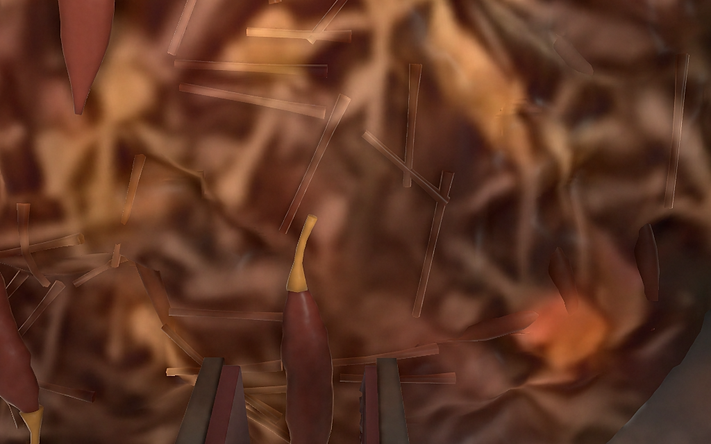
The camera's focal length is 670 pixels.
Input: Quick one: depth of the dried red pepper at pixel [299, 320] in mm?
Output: 132 millimetres
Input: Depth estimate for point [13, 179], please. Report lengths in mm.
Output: 132 millimetres
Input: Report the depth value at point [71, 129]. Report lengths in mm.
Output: 129 millimetres
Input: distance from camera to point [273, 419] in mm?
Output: 144 millimetres
